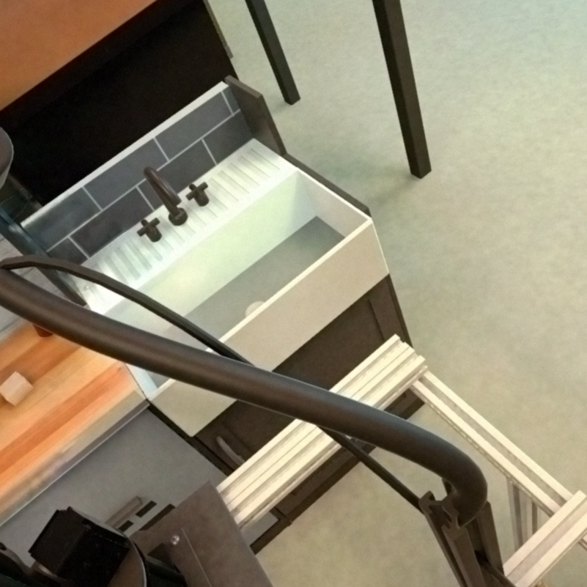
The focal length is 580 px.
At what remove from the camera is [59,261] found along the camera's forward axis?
0.642 ft

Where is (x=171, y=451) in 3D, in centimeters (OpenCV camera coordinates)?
(-15.9, 20.7, 75.4)

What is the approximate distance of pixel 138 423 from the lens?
27.20 inches

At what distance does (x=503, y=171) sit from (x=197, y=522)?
1218mm

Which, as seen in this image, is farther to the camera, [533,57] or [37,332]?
[533,57]

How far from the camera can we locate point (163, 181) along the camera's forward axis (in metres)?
0.709

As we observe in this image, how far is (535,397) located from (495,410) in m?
0.076

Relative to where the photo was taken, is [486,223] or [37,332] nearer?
[37,332]

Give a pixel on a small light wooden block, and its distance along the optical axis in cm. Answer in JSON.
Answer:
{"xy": [10, 393], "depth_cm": 70.6}

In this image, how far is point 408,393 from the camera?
1.044 m

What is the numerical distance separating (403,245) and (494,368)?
393 mm

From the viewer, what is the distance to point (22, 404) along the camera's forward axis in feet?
2.331

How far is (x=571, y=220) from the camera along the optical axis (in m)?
1.262

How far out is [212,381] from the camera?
0.600 feet

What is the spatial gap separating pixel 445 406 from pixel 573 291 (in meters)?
0.806

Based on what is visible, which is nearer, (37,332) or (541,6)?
(37,332)

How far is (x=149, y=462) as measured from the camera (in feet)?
2.428

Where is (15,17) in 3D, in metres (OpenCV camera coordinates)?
(-0.484, -0.482, 1.031)
